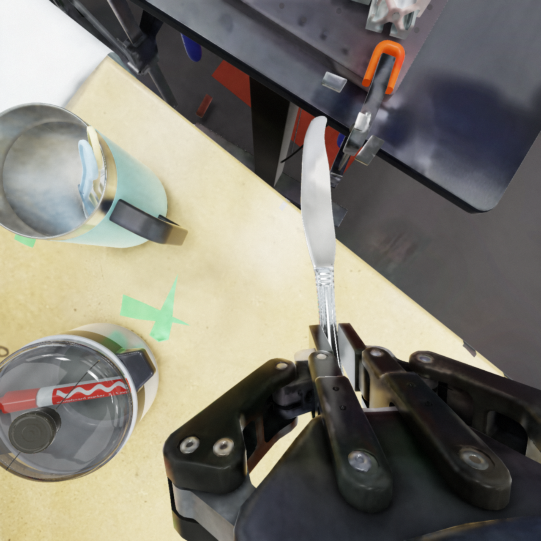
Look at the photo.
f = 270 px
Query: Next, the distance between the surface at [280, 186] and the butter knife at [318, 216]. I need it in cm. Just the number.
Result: 79.1
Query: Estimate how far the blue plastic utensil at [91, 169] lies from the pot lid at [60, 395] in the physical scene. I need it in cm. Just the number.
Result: 18.1
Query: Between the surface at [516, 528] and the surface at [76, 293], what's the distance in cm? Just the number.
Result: 35.1
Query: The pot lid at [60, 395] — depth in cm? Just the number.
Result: 21.4
